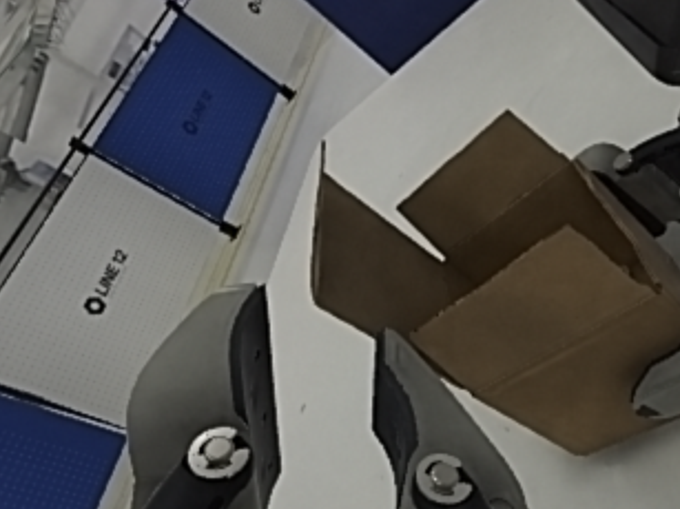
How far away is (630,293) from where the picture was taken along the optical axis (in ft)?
0.496

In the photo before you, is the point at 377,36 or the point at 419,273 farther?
the point at 377,36

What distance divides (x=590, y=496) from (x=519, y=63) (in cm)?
36.2

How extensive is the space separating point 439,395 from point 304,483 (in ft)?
1.074

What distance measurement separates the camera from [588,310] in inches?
6.20

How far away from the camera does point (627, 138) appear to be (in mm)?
298

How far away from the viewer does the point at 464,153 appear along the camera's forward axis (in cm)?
21.7

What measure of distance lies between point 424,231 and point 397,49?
0.600 meters

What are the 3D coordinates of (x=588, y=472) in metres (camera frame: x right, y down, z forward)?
(0.113, 0.099, 0.218)

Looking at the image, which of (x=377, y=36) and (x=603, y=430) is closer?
(x=603, y=430)

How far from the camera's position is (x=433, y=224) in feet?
0.783

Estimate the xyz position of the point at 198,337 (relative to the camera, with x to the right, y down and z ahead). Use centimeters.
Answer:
(-2.3, 1.4, 8.4)

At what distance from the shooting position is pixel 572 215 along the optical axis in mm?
228

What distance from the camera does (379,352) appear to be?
4.33 inches

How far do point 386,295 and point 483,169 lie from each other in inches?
3.00

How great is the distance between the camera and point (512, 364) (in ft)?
0.574
